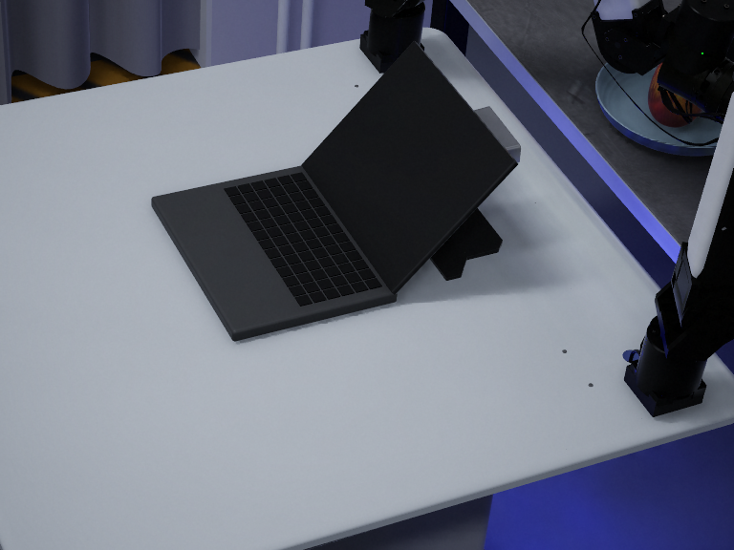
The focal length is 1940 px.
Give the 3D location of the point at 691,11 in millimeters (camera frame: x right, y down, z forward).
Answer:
(318, -258, 1904)

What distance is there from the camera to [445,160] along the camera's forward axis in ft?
6.279

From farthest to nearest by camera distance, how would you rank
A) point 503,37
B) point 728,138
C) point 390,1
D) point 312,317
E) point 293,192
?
point 503,37 > point 390,1 > point 293,192 > point 312,317 > point 728,138

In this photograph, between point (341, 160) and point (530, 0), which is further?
point (530, 0)

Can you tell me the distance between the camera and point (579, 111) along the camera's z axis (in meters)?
2.186

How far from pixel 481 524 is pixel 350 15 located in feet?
5.384

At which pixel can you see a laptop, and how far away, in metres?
(289, 218), 1.973 metres

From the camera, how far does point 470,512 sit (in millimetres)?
2065

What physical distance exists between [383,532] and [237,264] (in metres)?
0.332

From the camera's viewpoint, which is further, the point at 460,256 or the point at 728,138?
the point at 460,256

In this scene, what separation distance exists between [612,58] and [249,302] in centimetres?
46.1

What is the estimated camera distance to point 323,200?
6.560 ft

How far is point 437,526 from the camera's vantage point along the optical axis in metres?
2.055

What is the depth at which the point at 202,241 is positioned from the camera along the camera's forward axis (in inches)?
76.05

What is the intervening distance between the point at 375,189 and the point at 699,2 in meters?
0.370

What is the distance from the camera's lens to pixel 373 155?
198.0 cm

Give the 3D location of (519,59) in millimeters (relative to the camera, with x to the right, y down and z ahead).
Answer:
(177, -250, 2256)

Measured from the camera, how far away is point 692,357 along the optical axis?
1.762m
